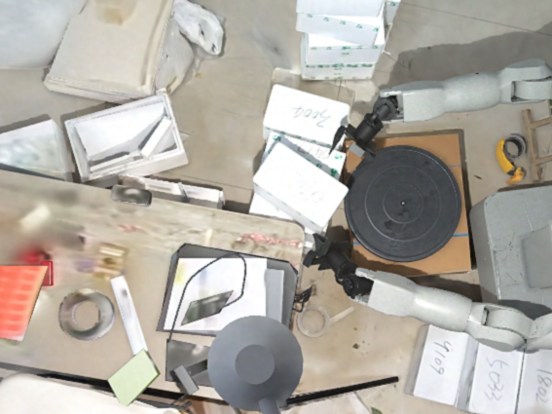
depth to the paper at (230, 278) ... 237 centimetres
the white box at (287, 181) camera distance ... 243 centimetres
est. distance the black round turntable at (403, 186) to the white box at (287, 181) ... 53 centimetres
